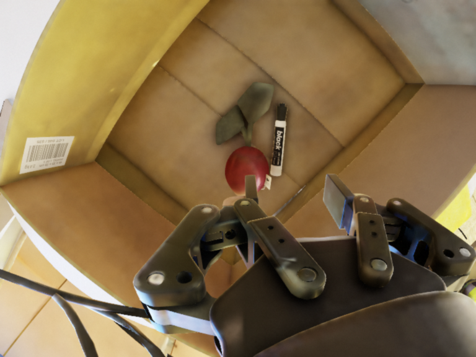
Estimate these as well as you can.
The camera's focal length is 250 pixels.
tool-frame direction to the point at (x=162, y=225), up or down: down
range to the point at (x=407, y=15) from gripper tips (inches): 10.1
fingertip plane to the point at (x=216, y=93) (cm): 26.3
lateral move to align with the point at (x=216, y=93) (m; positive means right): -0.077
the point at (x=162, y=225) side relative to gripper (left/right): left
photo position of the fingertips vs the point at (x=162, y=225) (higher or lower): higher
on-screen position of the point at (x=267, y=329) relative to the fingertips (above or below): below
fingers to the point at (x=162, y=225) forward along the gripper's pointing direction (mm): 155
